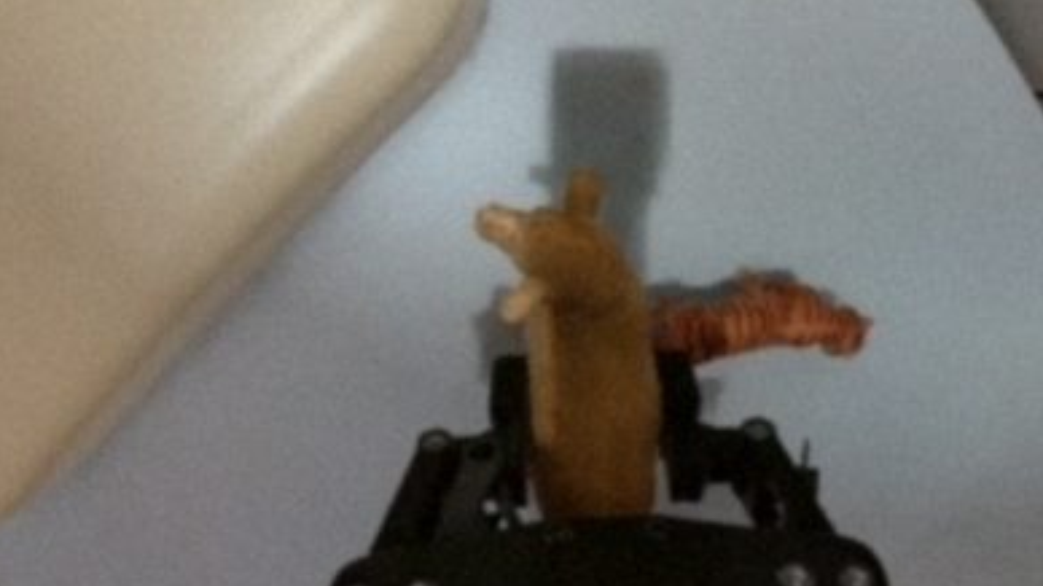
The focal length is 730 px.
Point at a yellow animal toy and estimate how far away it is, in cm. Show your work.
Pixel: (579, 439)
Edges: (530, 359), (650, 332)
Size in the image = √((650 - 530)² + (359 - 332)²) = 123 px
True size ≈ 2.6 cm
Depth = focal length · true size / size in the image = 730 · 2.6 / 123 = 15.4 cm
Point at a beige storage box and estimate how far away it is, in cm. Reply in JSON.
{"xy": [9, 270], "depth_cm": 19.2}
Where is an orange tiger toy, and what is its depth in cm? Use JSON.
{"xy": [775, 315], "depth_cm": 26.4}
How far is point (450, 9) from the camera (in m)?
0.214
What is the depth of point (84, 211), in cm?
19.5
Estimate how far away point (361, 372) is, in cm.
29.4
